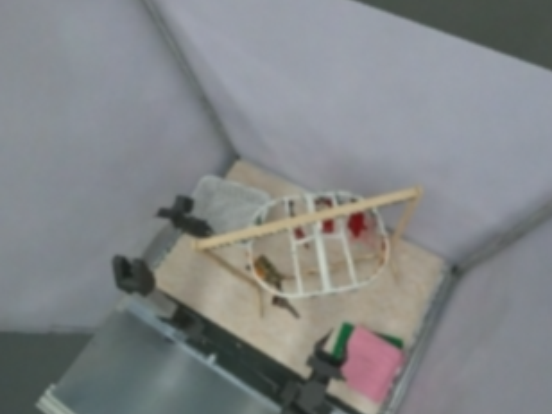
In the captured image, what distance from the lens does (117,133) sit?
1155 mm

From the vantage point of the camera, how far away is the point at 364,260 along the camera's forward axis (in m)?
1.290

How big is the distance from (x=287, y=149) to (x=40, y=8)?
743mm

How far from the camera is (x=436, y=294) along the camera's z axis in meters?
1.231

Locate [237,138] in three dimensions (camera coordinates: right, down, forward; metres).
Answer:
(-0.155, -0.300, 1.510)

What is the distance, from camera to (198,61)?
1.159 m

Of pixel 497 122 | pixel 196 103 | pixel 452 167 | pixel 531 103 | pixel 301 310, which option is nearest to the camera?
pixel 531 103

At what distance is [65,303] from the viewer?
1.272 metres

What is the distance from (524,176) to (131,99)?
116.9cm

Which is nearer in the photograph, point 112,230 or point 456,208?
point 456,208

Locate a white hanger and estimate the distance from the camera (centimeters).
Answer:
(258, 278), 85.8 centimeters

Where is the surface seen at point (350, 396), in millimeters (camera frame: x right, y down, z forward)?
(286, 731, 1088)

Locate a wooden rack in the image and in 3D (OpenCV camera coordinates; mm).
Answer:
[362,207], at (227, 0, 774)

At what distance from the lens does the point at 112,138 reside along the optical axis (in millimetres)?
1148

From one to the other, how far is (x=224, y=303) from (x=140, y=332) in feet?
1.194

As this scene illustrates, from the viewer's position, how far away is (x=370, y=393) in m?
1.060

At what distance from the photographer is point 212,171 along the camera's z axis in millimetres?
1640

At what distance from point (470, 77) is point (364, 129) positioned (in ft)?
1.122

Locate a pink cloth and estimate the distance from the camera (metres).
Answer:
[366, 361], 1.108 metres

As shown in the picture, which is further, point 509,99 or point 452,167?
point 452,167
